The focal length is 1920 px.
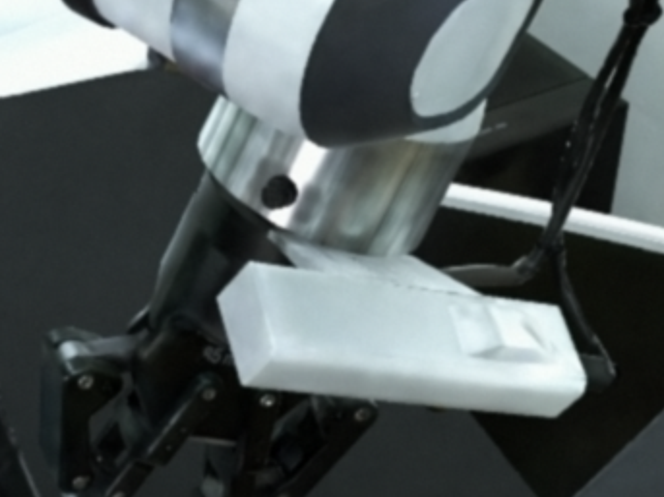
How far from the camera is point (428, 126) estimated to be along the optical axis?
566mm

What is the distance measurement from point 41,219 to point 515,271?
47.6cm

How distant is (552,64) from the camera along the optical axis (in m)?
1.826

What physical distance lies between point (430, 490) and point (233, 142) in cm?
35.1

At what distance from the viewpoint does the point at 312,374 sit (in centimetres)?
60.1

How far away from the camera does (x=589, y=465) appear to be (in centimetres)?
165.7

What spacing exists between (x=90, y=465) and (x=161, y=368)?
0.046 metres

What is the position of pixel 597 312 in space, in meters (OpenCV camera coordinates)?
(0.215, 0.052, 1.571)

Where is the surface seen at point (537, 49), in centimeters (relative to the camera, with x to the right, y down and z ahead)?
(19.4, -18.9, 184.9)

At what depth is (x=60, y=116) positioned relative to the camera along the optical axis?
1227 millimetres

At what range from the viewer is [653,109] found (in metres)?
2.027

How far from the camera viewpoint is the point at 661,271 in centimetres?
152.6

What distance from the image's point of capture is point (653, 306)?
5.072 feet

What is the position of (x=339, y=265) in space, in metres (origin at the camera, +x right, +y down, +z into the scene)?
(0.003, 0.006, 0.636)

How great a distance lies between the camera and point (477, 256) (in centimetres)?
158.7

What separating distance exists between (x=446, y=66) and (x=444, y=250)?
3.414 feet

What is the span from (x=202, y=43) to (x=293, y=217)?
0.367 ft
